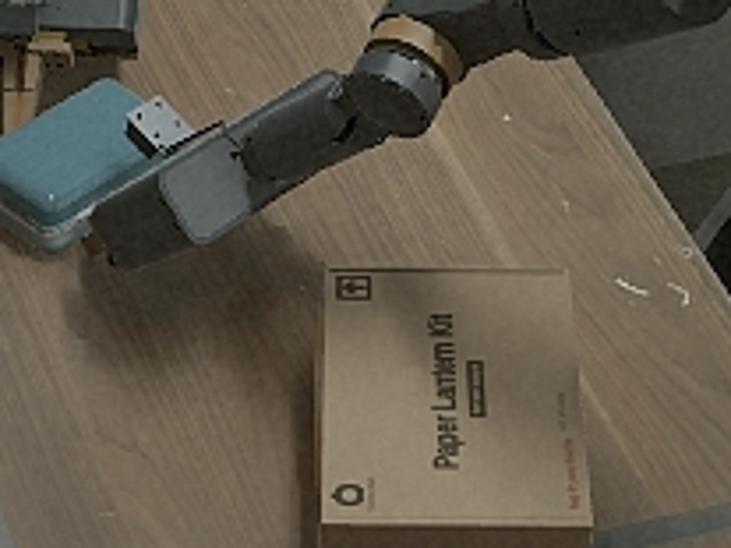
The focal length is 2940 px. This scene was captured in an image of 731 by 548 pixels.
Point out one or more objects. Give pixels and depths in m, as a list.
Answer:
- brown cardboard package (436, 475): 1.540 m

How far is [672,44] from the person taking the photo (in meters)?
3.12

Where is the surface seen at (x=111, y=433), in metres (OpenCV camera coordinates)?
(-0.143, 0.089, 1.650)

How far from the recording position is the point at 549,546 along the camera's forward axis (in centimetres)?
152.5

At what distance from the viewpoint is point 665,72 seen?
123.69 inches

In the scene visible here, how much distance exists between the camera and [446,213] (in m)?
1.80

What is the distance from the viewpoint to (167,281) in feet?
5.74

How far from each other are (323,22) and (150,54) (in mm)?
119

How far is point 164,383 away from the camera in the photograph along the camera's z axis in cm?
168.2

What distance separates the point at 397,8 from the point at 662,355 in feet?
0.98

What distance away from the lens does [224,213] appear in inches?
63.86

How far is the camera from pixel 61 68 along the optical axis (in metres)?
1.85

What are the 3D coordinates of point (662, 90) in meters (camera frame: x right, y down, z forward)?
(0.317, -0.197, 3.156)
